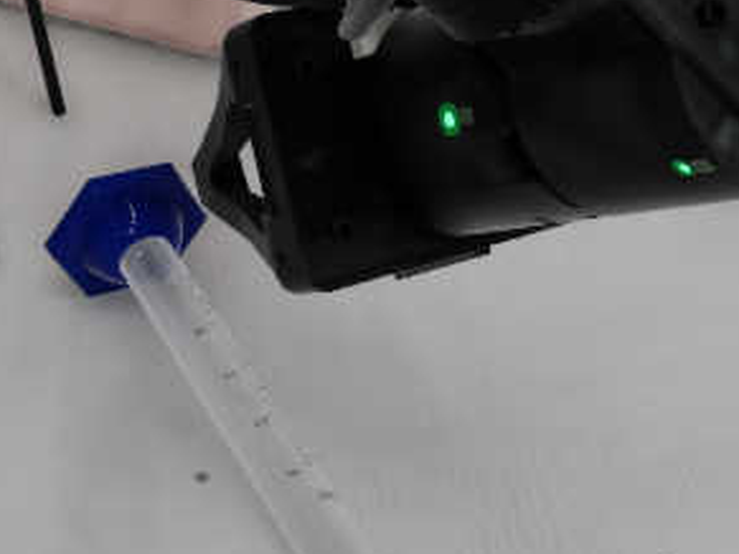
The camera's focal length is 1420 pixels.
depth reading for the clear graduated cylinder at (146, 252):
48 cm
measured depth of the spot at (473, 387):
50 cm
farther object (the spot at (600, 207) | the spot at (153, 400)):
the spot at (153, 400)
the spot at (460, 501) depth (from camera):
46 cm
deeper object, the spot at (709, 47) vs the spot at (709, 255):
the spot at (709, 255)
